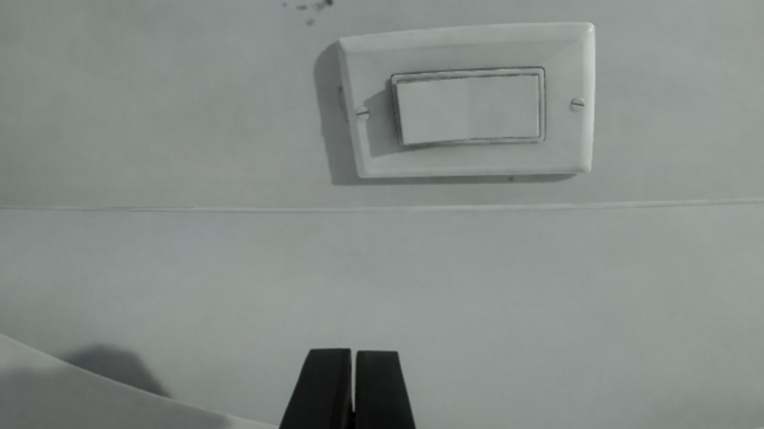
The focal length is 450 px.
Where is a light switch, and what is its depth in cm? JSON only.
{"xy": [504, 112], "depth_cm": 18.3}
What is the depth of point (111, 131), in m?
0.256
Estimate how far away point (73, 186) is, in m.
0.291
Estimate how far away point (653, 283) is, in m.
0.146
